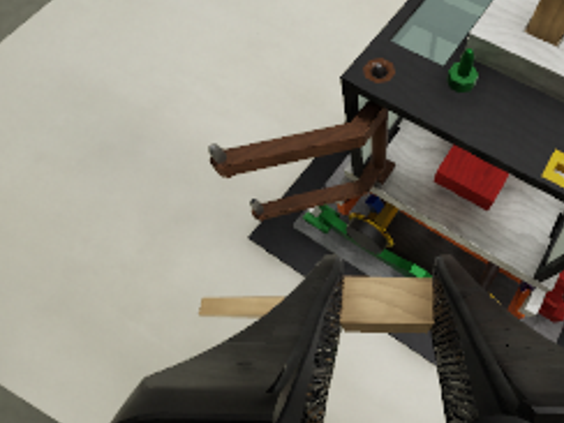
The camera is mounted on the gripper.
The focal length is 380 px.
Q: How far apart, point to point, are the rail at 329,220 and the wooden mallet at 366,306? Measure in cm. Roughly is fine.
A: 23
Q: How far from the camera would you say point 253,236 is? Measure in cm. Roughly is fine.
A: 38
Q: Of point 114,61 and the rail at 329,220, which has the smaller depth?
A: rail at 329,220
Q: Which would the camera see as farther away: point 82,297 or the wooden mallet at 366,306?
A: point 82,297
